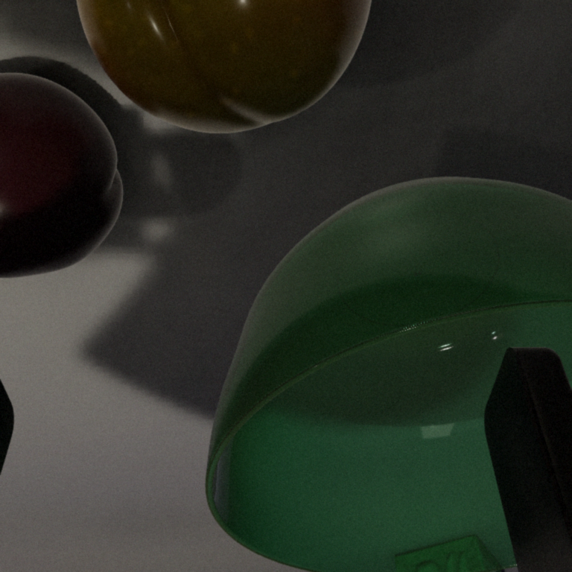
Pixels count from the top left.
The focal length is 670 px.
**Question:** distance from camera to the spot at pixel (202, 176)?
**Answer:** 21.1 cm

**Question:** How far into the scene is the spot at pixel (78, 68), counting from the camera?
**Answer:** 18.3 cm

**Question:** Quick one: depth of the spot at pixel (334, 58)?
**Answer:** 12.8 cm

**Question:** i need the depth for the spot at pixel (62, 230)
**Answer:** 16.6 cm

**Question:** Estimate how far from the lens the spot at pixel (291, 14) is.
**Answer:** 11.6 cm

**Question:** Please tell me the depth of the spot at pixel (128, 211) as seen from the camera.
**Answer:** 21.9 cm

